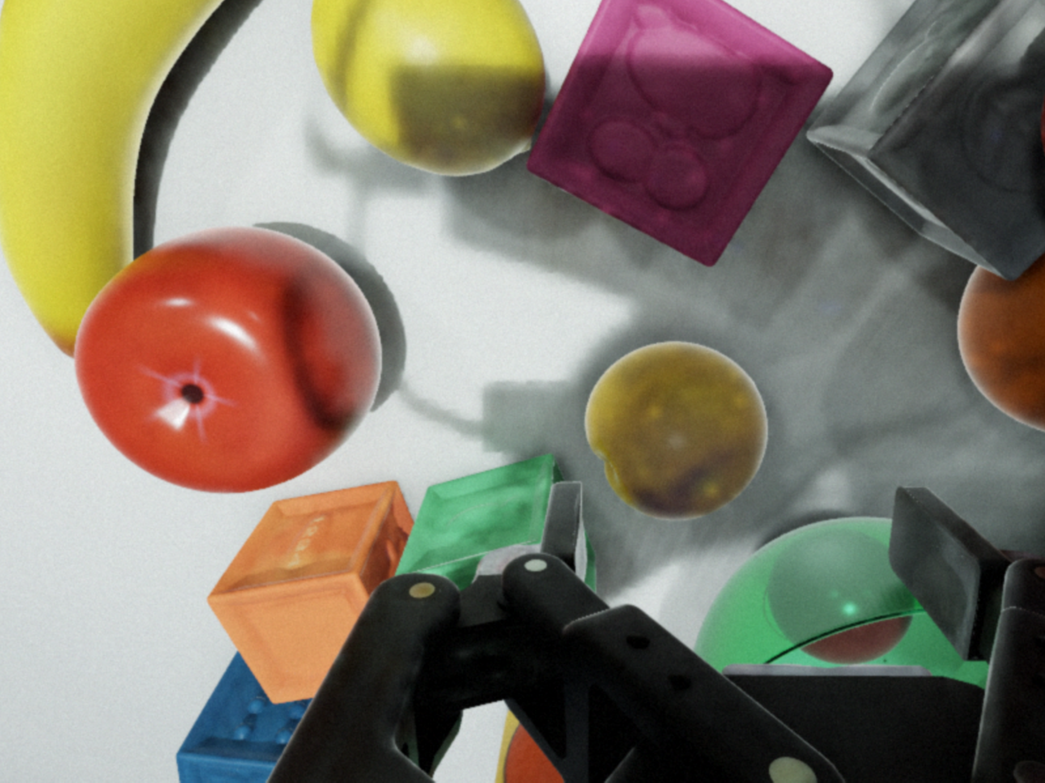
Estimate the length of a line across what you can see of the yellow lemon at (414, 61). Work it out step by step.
True size ≈ 5.4 cm
Opposite edges: (315, 61), (543, 61)
Size in pixels = 543 - 315 = 228 px
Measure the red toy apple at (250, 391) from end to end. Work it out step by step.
True size ≈ 6.9 cm
Opposite edges: (154, 247), (304, 471)
Size in pixels = √((304 - 154)² + (471 - 247)²) = 270 px
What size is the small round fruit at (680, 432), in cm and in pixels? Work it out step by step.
True size ≈ 5.7 cm
Opposite edges: (639, 349), (719, 509)
Size in pixels = √((719 - 639)² + (509 - 349)²) = 179 px
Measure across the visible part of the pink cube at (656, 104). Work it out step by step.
True size ≈ 5.4 cm
Opposite edges: (576, 54), (771, 176)
Size in pixels = √((771 - 576)² + (176 - 54)²) = 230 px
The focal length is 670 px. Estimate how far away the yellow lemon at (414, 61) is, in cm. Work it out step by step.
Distance = focal length · true size / size in pixels = 670 · 5.4 / 228 = 15.9 cm
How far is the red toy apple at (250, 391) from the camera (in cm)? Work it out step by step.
Distance = focal length · true size / size in pixels = 670 · 6.9 / 270 = 17.1 cm
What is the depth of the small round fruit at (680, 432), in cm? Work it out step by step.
Distance = focal length · true size / size in pixels = 670 · 5.7 / 179 = 21.3 cm
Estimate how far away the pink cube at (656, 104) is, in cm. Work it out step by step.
Distance = focal length · true size / size in pixels = 670 · 5.4 / 230 = 15.7 cm
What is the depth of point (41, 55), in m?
0.160
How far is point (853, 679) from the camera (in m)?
0.094
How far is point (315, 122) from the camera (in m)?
0.207
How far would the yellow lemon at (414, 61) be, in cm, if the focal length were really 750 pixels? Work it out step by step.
Distance = focal length · true size / size in pixels = 750 · 5.4 / 228 = 17.8 cm
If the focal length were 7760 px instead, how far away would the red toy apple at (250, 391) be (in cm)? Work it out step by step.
Distance = focal length · true size / size in pixels = 7760 · 6.9 / 270 = 198.3 cm
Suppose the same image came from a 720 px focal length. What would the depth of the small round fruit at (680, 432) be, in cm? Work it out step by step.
Distance = focal length · true size / size in pixels = 720 · 5.7 / 179 = 22.9 cm
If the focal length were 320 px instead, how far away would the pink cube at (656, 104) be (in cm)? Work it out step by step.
Distance = focal length · true size / size in pixels = 320 · 5.4 / 230 = 7.5 cm
